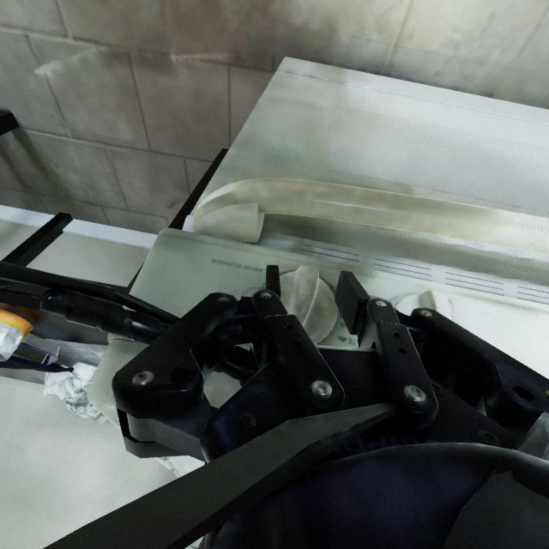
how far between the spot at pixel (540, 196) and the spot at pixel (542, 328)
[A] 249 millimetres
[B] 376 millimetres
A

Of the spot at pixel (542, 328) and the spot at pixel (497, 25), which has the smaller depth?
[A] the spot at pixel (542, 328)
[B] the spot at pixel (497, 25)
A

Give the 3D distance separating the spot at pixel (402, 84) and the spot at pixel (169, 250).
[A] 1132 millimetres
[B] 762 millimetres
B

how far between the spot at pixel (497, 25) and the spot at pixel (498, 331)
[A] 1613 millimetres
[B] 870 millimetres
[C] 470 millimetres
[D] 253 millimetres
B

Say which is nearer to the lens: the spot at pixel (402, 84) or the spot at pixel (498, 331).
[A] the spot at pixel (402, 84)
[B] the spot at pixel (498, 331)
B

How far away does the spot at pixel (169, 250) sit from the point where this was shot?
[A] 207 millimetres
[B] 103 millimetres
A

